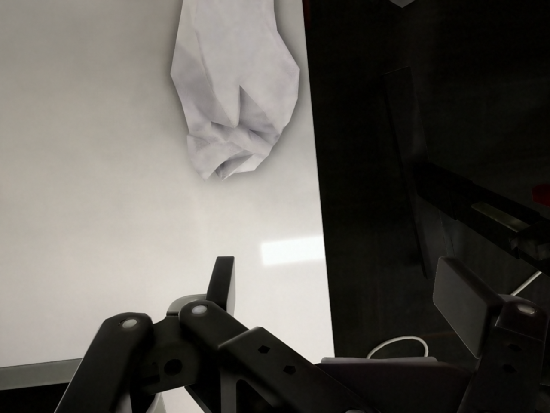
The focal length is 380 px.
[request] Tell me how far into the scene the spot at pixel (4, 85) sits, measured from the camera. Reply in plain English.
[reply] The spot at pixel (4, 85) sits 8.7 inches from the camera.
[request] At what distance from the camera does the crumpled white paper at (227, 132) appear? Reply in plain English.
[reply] The crumpled white paper at (227, 132) appears at a camera distance of 8.0 inches.
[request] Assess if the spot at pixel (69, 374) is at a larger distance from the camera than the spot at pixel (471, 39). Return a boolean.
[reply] False
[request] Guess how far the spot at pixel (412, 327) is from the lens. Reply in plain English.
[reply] The picture puts the spot at pixel (412, 327) at a depth of 50.6 inches.
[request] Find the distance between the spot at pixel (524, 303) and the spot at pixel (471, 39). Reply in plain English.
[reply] The vector from the spot at pixel (524, 303) to the spot at pixel (471, 39) has a length of 44.1 inches.
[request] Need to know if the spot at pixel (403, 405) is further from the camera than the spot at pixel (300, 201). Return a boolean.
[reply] False
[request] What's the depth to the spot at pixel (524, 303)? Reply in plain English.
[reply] Relative to the camera, the spot at pixel (524, 303) sits at a depth of 4.7 inches.
